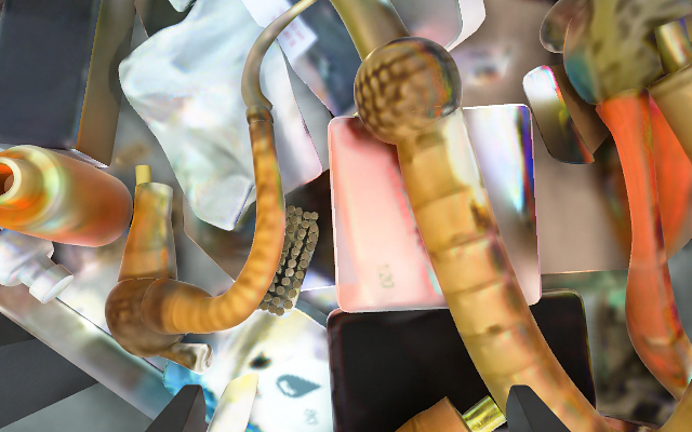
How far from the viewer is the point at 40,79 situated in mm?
279

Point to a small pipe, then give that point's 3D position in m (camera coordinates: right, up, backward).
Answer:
(155, 322), at (-0.102, -0.057, -0.269)

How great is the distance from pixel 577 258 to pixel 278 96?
21.5 cm

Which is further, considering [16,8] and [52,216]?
[16,8]

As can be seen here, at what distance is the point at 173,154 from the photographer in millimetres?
311

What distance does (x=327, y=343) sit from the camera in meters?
0.299

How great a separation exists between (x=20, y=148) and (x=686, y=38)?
34.1 cm

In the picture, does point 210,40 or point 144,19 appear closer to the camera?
point 210,40

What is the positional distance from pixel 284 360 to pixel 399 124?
0.151m

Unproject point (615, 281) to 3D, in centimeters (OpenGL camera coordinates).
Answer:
(17.7, -4.3, -33.0)

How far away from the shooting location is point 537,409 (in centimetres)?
11.5

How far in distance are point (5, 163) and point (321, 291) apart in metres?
0.181

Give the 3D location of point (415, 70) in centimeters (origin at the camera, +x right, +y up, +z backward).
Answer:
(3.3, 6.8, -23.5)

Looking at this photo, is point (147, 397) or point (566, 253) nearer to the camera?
point (147, 397)

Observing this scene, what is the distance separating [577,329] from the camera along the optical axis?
314 mm

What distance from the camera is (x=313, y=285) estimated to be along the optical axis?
0.315 metres

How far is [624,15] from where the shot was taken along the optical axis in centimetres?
27.6

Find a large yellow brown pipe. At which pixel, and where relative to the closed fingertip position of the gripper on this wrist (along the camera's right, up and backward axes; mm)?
(426,102), offset (36, 100, -110)

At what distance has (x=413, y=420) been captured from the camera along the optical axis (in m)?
0.263

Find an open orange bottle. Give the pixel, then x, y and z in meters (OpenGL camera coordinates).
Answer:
(92,205), at (-0.133, 0.005, -0.263)
